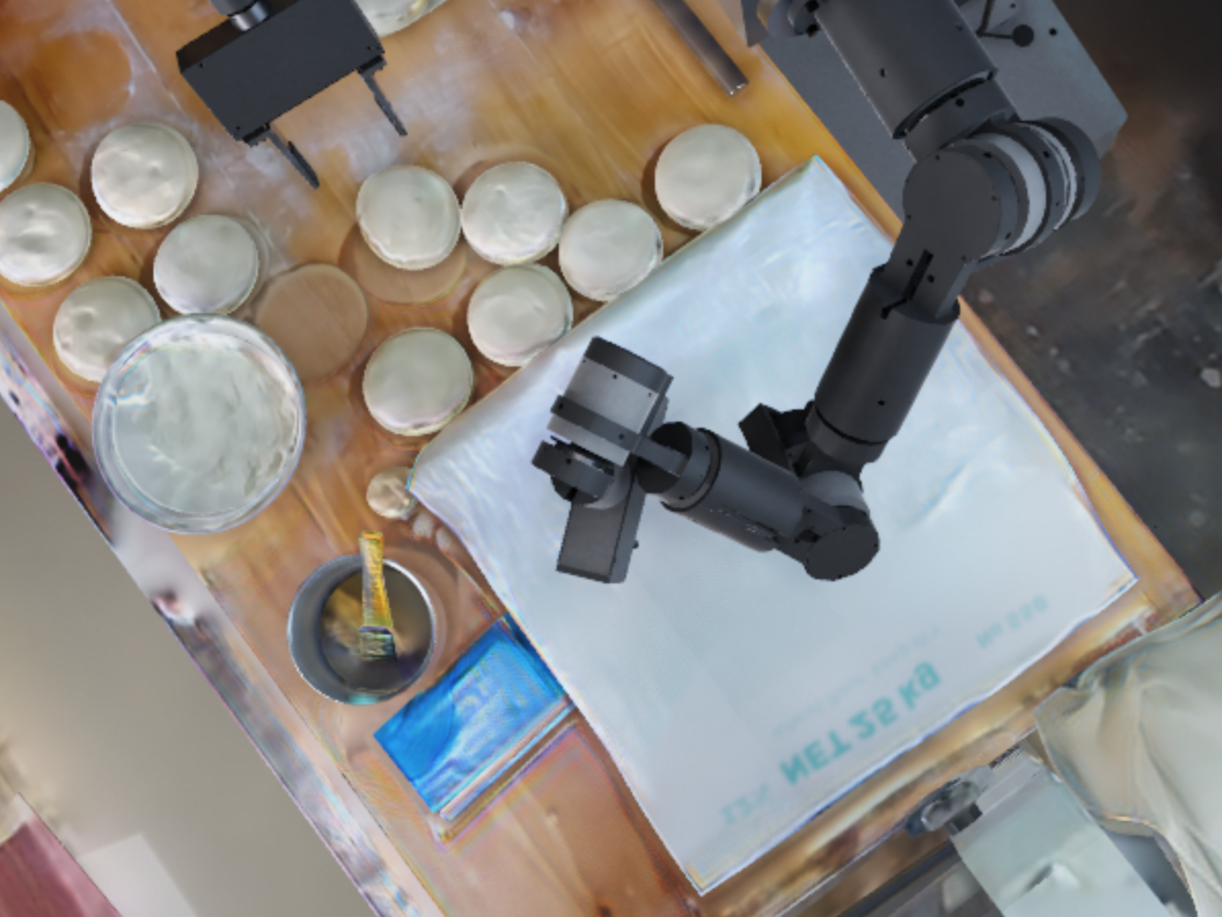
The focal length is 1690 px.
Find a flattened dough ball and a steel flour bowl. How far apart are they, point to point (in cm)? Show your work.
Flattened dough ball: pixel (217, 260), depth ~ 162.5 cm
Steel flour bowl: pixel (179, 445), depth ~ 160.4 cm
Gap in the image plane ~ 17.9 cm
Depth gap = 162.5 - 160.4 = 2.1 cm
Straight-line distance = sqrt(gap in the image plane**2 + depth gap**2) = sqrt(17.9**2 + 2.1**2) = 18.0 cm
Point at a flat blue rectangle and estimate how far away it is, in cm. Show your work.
Location: (445, 754)
Edges: (408, 781), (542, 659)
Apparent size = sqrt((542 - 408)**2 + (781 - 659)**2) = 181 px
Physical size ~ 16.8 cm
Distance = focal length * physical size / apparent size = 1690 * 16.8 / 181 = 156.9 cm
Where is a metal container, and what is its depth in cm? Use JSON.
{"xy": [326, 596], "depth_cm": 159.5}
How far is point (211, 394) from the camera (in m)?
1.613
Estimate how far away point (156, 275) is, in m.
1.634
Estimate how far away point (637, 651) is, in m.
1.545
